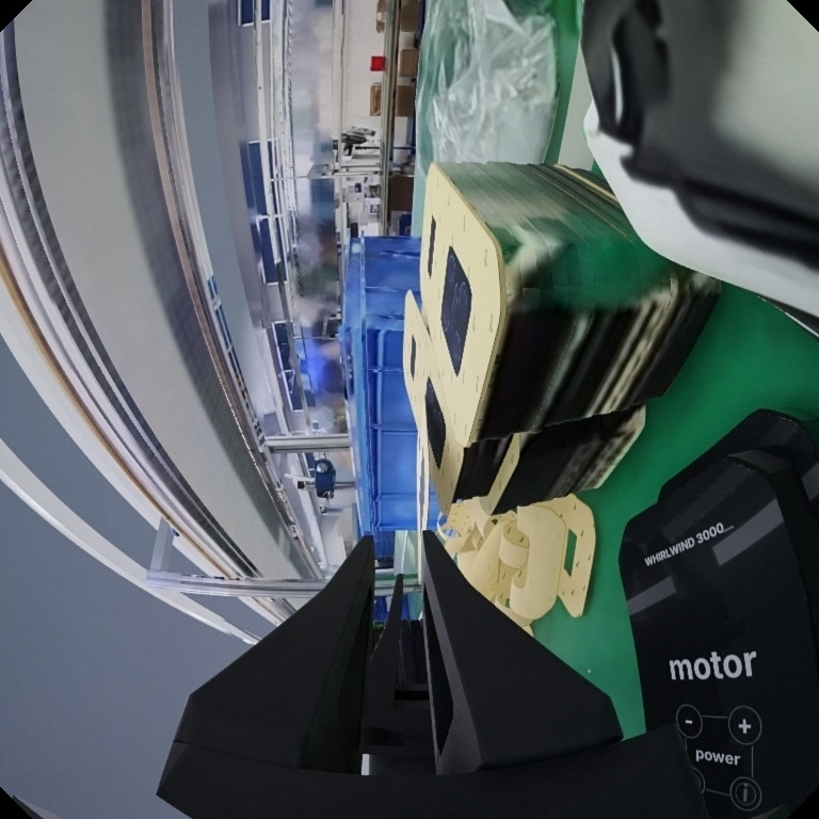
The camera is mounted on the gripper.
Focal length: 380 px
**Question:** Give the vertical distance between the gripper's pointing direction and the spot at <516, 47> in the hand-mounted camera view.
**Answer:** Up 0.265 metres

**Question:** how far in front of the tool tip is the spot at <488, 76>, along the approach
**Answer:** Approximately 0.244 metres

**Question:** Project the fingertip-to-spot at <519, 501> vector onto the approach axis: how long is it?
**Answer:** Approximately 0.088 metres

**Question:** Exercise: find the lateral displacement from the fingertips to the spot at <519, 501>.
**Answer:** Right 0.069 metres

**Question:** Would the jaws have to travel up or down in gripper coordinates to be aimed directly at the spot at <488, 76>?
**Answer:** Up

